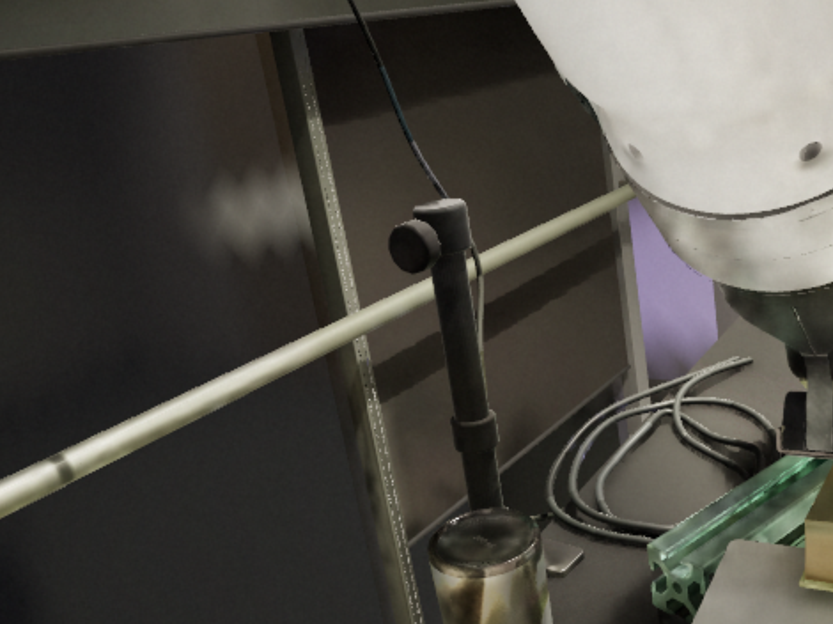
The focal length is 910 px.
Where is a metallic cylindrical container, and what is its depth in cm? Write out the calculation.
Location: (486, 578)
Edge pixels: (439, 607), (547, 586)
Apparent size = sqrt((547 - 439)^2 + (607 - 586)^2) = 110 px
Physical size: about 5.8 cm
Depth = focal length * physical size / apparent size = 910 * 5.8 / 110 = 48.0 cm
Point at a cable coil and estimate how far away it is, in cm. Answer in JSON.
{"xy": [635, 397], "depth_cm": 76.5}
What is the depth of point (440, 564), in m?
0.471
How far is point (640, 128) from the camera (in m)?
0.216
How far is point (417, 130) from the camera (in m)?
1.624
